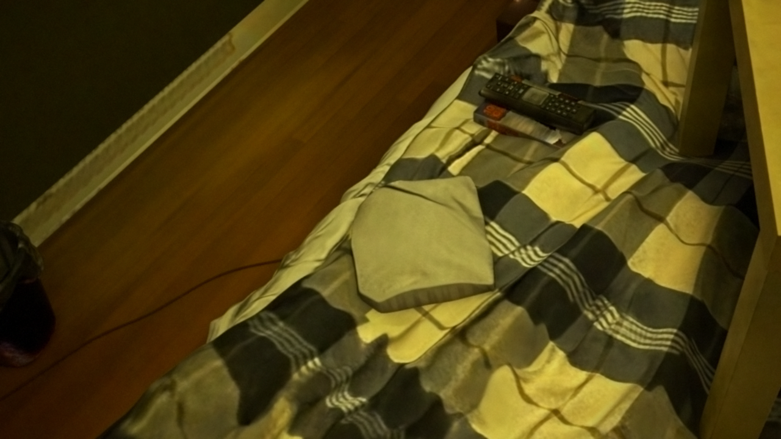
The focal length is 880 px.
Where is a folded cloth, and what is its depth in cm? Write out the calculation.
Pixel: (391, 253)
Endpoints: (352, 254), (485, 229)
Apparent size = sqrt((485 - 352)**2 + (254 - 229)**2) = 135 px
Physical size ~ 18.8 cm
Depth = focal length * physical size / apparent size = 880 * 18.8 / 135 = 122.5 cm
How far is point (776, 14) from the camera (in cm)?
87.6
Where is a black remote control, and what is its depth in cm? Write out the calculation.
Pixel: (542, 101)
Endpoints: (485, 84), (591, 124)
Apparent size = sqrt((591 - 485)**2 + (124 - 84)**2) = 113 px
Physical size ~ 18.1 cm
Depth = focal length * physical size / apparent size = 880 * 18.1 / 113 = 141.0 cm
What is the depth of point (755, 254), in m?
0.799
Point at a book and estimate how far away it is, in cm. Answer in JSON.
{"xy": [537, 129], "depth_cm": 137.0}
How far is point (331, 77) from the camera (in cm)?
260.8
